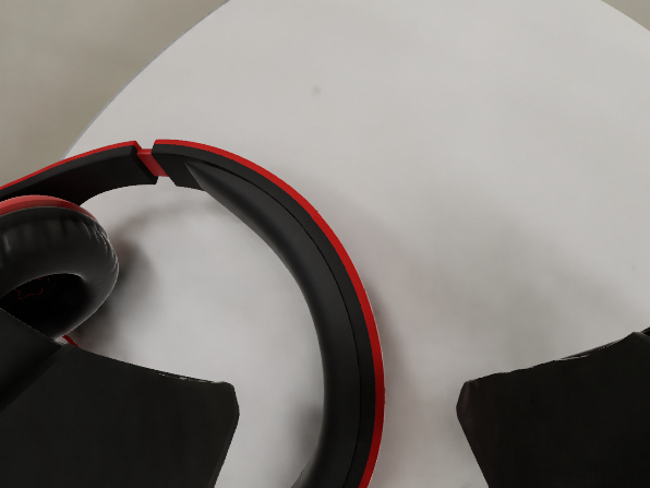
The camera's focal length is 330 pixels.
does the spot at pixel (329,370) exceed 100mm in distance from the camera
(yes/no) No.
From this vantage point, how far off is the spot at pixel (394,281)? I need it in mm. Leave out the unit. 125
How far is the spot at pixel (394,281) away from the spot at pixel (121,174)? I need it in mm. Leave out the unit. 122
Would the spot at pixel (648,144) be more than 290mm from the camera in this shot? (yes/no) No.
How far back from the lens is the spot at pixel (309,453)? I need it in mm. Leave out the unit. 107
Estimate depth: the spot at pixel (189,310). I need it in mm. Leave out the unit. 135
For this image, is the spot at pixel (416,396) less than 200mm away from the camera? (yes/no) Yes.
